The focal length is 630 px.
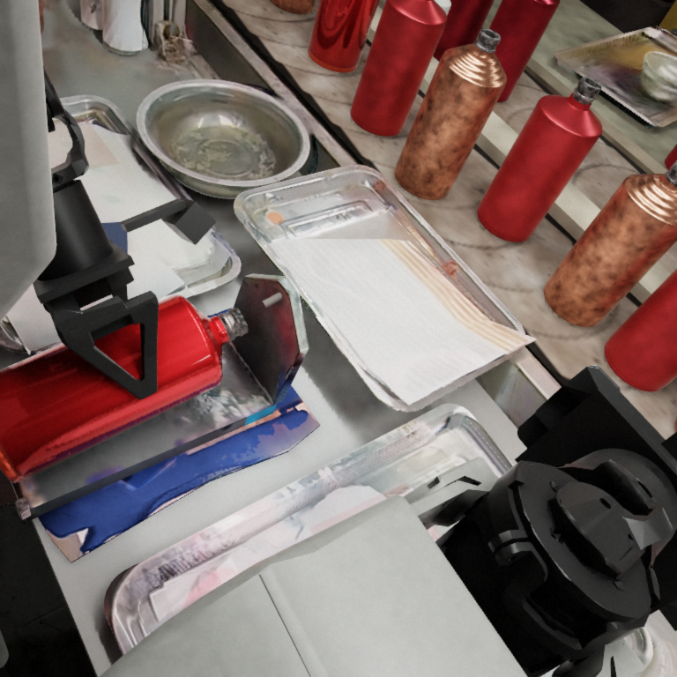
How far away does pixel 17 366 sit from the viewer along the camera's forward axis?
45.8 centimetres

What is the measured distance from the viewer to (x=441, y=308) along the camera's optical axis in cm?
66.2

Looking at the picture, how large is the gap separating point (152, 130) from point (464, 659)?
28.54 inches

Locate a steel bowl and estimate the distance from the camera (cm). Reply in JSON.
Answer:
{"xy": [234, 133], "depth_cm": 84.4}

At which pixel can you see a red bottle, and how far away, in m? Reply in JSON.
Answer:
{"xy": [520, 182], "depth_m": 0.745}

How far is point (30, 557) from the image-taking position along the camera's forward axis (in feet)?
3.135

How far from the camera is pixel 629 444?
33.0cm

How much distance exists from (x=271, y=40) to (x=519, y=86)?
1.453ft

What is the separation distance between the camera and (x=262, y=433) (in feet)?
1.932

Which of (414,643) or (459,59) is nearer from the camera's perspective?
(414,643)

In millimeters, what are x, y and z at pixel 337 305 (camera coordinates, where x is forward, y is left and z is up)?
(626, 1, 33)

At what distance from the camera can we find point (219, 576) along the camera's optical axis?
1.606 ft

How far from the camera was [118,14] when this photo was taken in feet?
2.860

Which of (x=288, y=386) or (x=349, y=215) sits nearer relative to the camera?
(x=288, y=386)

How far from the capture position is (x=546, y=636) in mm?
207

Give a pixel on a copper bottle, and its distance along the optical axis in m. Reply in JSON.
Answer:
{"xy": [464, 116], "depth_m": 0.719}

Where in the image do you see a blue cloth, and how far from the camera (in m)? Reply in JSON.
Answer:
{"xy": [279, 433], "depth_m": 0.594}

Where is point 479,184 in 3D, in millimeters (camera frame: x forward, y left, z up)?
(872, -194, 212)

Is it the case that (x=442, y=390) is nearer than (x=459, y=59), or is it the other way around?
(x=442, y=390)

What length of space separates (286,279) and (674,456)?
33.4 cm

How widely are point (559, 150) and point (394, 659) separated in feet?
2.126
